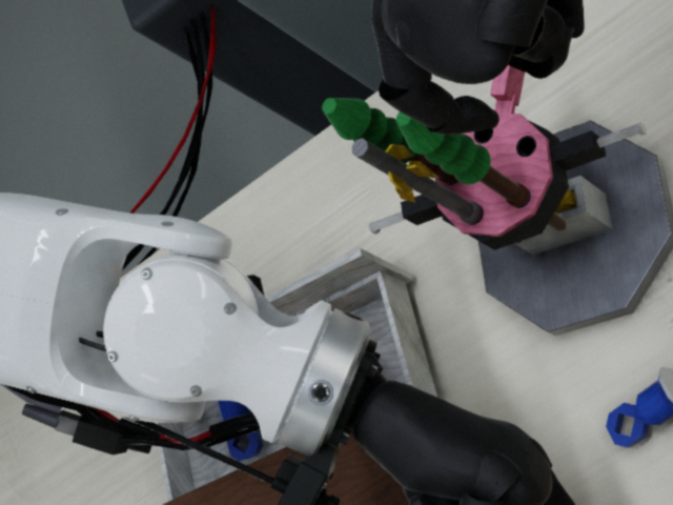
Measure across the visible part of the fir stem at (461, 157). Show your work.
Real size ~ 2.2 cm
Edge pixels: (451, 174), (473, 140)
Size in pixels = sqrt((473 - 451)**2 + (174 - 140)**2) = 40 px
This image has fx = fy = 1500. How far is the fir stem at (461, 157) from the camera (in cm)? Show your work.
Depth = focal length * real size / size in pixels = 1500 * 2.2 / 40 = 82.5 cm
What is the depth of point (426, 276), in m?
1.063
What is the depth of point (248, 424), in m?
0.862
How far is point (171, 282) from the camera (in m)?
0.772
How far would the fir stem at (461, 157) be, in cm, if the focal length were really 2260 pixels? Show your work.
Depth = focal length * real size / size in pixels = 2260 * 2.2 / 40 = 124.3 cm
